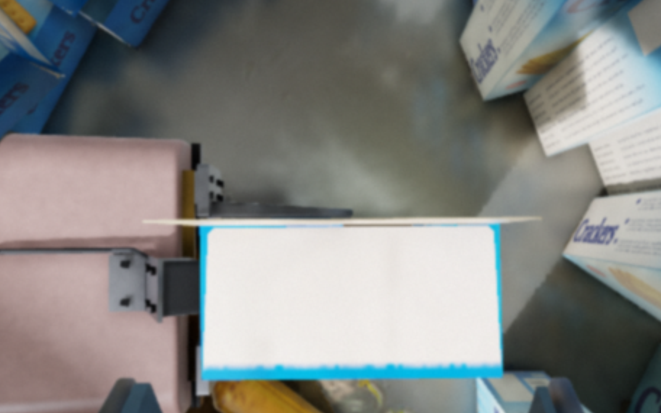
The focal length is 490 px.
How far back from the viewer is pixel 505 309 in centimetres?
41.2

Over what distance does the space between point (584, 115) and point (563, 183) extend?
0.101 metres

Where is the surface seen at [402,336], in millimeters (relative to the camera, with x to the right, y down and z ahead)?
(27, 48, 177)

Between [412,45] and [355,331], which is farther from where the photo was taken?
[412,45]

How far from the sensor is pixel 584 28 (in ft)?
0.929

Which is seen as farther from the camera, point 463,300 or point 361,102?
point 361,102

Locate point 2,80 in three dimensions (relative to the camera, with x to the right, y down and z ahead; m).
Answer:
(-0.216, -0.083, 0.346)

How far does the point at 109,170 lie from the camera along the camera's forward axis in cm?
24.7

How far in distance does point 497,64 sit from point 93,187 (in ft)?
0.906

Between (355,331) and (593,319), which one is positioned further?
(593,319)

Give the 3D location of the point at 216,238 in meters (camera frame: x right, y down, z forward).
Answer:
(-0.041, 0.012, 0.183)

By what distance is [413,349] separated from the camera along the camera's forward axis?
6.95 inches

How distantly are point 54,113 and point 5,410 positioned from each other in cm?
28.8

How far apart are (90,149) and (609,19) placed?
28.1 cm

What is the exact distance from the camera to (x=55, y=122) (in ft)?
1.474

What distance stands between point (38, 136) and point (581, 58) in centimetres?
31.3

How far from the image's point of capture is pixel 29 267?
24.2 centimetres

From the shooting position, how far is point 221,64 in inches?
17.26

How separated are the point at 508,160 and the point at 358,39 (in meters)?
0.166

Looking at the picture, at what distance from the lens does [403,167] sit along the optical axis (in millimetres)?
423

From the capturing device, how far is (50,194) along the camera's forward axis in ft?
0.801
